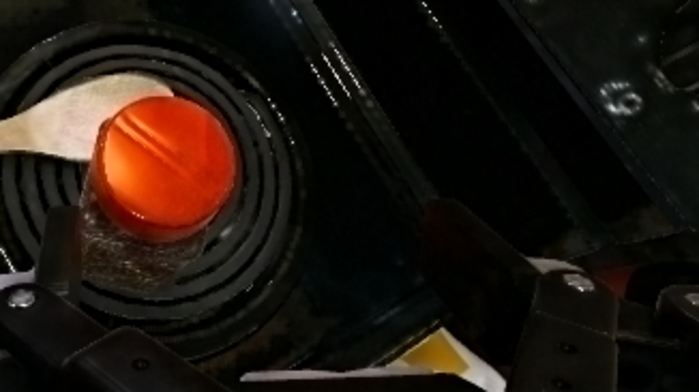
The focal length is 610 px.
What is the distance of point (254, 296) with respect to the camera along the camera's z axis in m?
0.399

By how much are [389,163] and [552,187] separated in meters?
0.107

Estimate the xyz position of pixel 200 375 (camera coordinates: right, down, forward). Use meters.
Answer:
(-0.020, 0.024, 0.083)

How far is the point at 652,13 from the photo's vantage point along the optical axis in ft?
1.069

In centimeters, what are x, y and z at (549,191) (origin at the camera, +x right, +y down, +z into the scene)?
(11.1, -0.6, 42.2)

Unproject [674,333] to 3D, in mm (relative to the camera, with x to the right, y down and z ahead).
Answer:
(53, 22, 133)

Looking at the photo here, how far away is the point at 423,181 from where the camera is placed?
18.75 inches

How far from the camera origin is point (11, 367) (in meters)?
0.094

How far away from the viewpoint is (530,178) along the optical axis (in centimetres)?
42.7

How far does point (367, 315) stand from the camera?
435mm

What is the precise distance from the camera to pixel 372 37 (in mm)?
460

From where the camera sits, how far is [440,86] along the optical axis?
0.441 m

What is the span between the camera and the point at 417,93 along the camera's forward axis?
454mm
